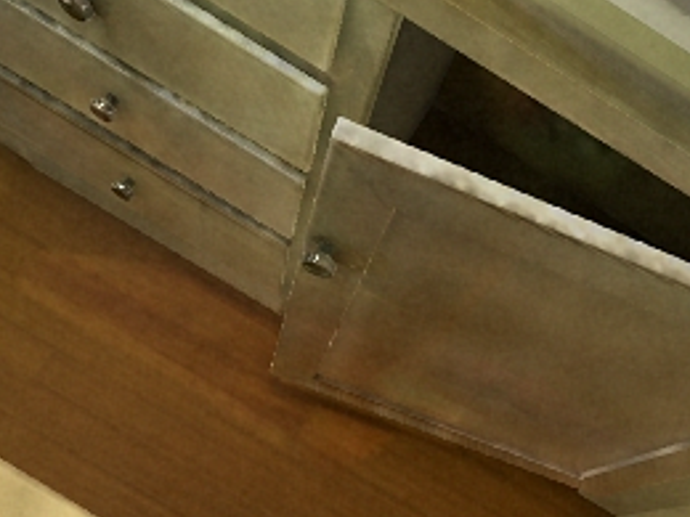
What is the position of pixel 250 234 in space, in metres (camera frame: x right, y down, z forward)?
(-0.111, -0.027, 1.081)

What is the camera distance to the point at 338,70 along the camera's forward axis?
2.324 feet

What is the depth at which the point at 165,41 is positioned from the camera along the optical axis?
2.601 feet

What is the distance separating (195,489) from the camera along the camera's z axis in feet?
4.03

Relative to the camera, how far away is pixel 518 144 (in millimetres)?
1354

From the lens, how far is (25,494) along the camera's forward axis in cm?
36.3

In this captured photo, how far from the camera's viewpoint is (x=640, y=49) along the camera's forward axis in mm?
484

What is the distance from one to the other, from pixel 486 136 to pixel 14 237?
721 mm

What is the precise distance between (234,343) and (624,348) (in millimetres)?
710

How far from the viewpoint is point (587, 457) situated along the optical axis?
1067 mm

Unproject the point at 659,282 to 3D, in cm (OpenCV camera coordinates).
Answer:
(21.7, 1.6, 58.3)

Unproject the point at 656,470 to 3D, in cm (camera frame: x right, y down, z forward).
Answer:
(36.9, 25.1, 98.4)

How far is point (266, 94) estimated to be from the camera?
773 millimetres

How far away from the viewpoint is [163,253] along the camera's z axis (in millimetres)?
1344
